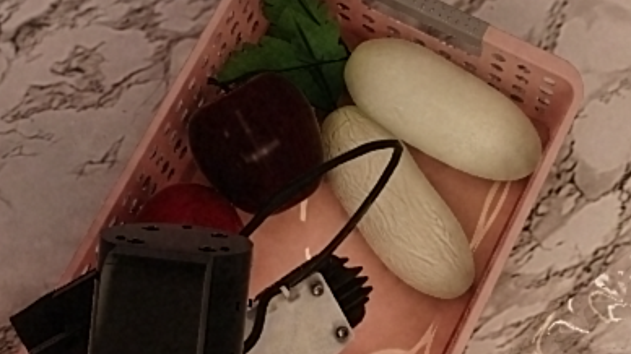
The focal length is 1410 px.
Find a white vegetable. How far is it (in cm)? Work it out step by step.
Position in the image: (441, 103)
Edge pixels: (258, 41), (541, 144)
Span in the image = sqrt((541 - 258)^2 + (144 - 41)^2) = 301 px
Actual span: about 17.9 cm
Depth = focal length * actual span / span in the image = 1410 * 17.9 / 301 = 83.9 cm
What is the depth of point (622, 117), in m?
0.882
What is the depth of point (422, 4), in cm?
80.5
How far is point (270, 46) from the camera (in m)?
0.839
